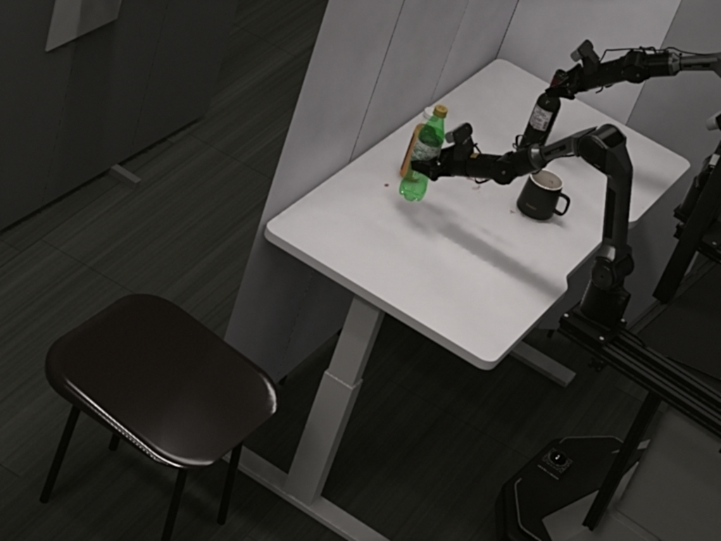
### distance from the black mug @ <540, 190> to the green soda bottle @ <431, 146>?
About 0.34 metres apart.

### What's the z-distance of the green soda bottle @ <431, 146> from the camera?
4.17 metres.

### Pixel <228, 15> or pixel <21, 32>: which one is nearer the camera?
It's pixel <21, 32>.

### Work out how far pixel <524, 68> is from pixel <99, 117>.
My estimate is 1.18 metres.

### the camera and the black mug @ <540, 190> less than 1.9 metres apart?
No.

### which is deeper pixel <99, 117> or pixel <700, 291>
The more distant is pixel <99, 117>.

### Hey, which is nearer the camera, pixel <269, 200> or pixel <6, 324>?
That's pixel <269, 200>.

